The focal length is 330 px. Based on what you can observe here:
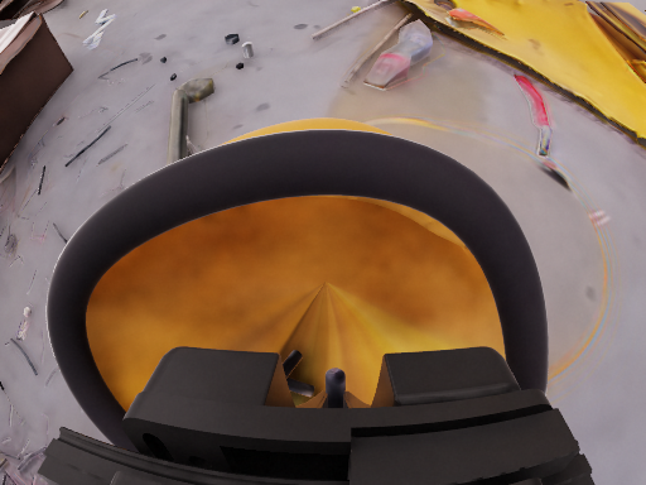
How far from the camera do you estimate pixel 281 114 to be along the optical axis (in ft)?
0.998

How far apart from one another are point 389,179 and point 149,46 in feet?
1.578

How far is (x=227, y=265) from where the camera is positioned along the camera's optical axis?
0.714ft

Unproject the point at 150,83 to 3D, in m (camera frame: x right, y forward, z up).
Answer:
(-0.216, 0.336, 0.199)

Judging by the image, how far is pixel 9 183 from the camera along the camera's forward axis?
0.965 feet

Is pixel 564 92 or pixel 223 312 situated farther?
pixel 564 92

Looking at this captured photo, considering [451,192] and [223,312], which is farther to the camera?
[223,312]

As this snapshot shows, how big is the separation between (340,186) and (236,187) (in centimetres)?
2.9

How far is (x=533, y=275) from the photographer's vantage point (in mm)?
95

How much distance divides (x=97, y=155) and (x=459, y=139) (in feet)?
1.273

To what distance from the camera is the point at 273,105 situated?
309 mm

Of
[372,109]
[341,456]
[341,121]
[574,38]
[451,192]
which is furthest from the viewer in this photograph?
[574,38]

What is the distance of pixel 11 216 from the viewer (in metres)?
0.274

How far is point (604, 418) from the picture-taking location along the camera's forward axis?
0.185m

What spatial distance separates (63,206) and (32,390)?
0.197m

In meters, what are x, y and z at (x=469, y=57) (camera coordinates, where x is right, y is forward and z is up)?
(0.189, 0.343, 0.238)

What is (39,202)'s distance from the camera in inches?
10.97
